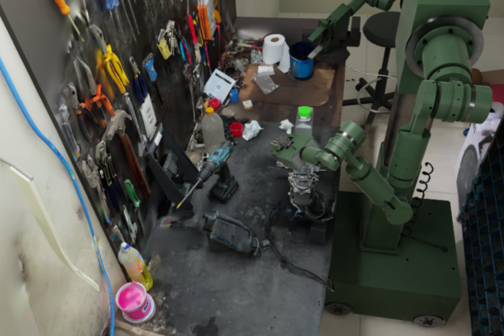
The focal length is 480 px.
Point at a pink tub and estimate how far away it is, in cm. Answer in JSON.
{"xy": [129, 297], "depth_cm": 142.4}
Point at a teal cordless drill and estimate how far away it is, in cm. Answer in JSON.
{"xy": [222, 192], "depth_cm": 169.0}
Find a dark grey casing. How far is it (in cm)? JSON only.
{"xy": [223, 235], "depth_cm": 145.7}
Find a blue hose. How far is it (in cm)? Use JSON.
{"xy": [33, 124], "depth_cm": 94.5}
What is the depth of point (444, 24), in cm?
121.5
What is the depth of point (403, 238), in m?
2.217
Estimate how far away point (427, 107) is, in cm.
110.6
